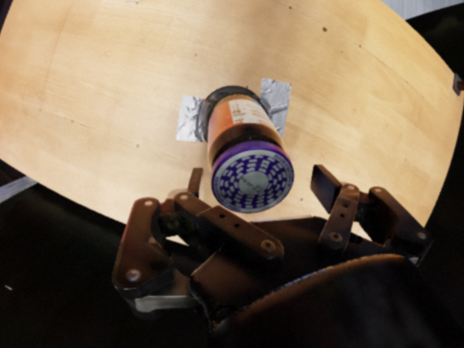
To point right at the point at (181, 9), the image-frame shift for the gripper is up.
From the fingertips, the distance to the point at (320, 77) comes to 0.25 meters.
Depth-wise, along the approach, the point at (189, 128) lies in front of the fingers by 0.17 meters.
